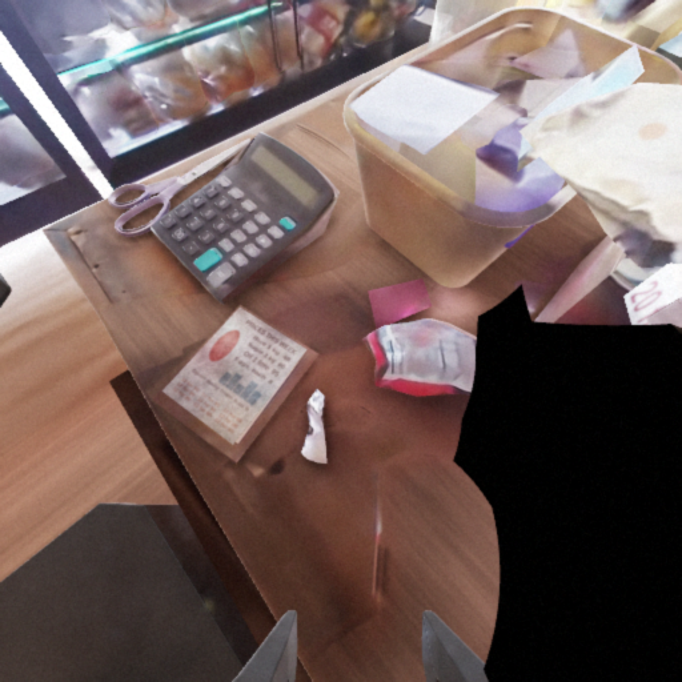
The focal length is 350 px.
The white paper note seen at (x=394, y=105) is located 29 cm from the end effector's fingertips.
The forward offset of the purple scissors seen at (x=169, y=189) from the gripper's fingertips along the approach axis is 27 cm.
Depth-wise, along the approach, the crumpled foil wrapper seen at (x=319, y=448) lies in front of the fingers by 15 cm.
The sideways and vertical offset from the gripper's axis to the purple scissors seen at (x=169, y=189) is 18 cm left and 23 cm up.
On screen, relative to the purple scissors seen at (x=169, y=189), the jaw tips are lower.
